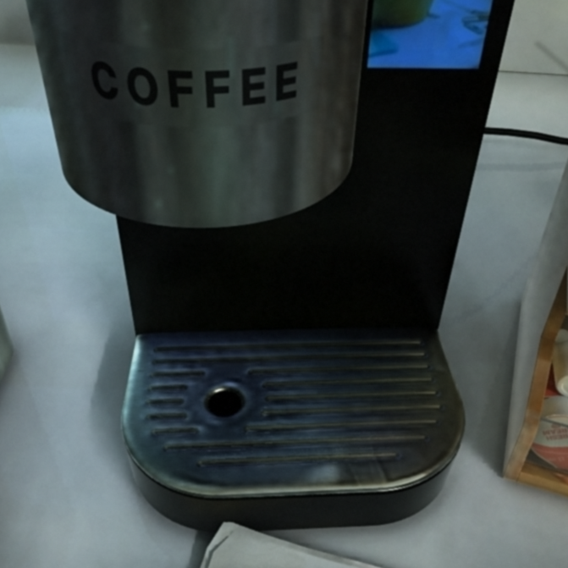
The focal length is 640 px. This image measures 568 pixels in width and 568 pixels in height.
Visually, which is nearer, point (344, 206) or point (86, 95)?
point (86, 95)

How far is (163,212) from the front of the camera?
21.6cm

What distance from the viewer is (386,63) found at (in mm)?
307

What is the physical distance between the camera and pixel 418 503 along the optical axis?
34.6 centimetres

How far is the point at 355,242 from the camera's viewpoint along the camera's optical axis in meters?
0.37

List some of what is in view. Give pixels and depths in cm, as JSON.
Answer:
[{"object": "drip tray", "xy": [252, 508], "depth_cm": 32.9}, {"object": "coffee maker component", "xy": [177, 390], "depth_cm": 37.2}]

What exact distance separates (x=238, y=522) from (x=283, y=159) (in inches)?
8.30

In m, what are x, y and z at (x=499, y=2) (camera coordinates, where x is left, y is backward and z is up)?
(-0.100, -0.292, 0.131)

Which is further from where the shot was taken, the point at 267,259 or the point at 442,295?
the point at 442,295

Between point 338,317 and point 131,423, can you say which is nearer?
point 131,423

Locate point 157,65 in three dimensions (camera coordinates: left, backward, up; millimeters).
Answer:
(37, -185, 63)

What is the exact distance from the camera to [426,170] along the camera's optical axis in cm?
34.5

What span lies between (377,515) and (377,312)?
0.13m

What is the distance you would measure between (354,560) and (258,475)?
67mm

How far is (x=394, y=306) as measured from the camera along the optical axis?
406mm

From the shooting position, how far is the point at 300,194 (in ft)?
0.74

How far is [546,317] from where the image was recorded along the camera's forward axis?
0.35 meters
